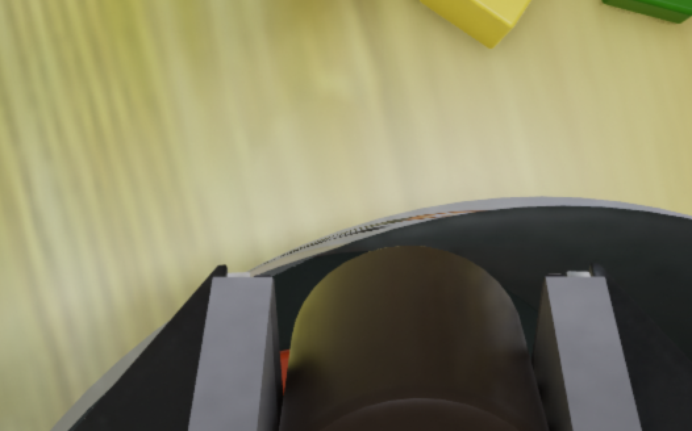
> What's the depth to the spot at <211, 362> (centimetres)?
About 10.0 cm.
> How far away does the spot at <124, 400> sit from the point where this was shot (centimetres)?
About 9.7 cm.
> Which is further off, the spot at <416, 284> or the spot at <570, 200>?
The spot at <570, 200>.
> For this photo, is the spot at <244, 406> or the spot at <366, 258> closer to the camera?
The spot at <244, 406>.
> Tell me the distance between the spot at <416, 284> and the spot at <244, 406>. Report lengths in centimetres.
About 2.7 cm.
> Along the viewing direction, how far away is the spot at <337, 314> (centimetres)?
About 11.4 cm.
